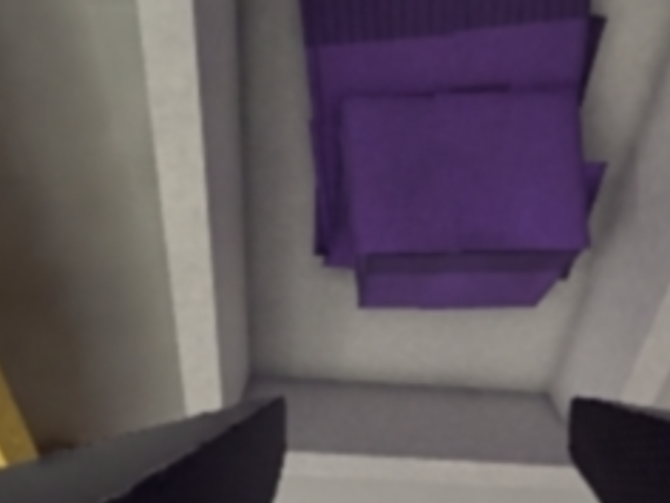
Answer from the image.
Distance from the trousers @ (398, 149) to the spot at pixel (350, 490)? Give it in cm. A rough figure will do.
33 cm
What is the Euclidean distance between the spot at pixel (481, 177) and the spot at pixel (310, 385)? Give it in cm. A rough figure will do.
21 cm
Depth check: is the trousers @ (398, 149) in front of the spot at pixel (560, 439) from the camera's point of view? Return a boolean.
True
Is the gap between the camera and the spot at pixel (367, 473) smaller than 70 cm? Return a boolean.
True
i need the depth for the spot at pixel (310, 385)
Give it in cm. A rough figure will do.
35 cm
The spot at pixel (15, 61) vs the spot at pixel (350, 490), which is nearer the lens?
The spot at pixel (15, 61)
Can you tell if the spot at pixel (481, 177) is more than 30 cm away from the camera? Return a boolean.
False
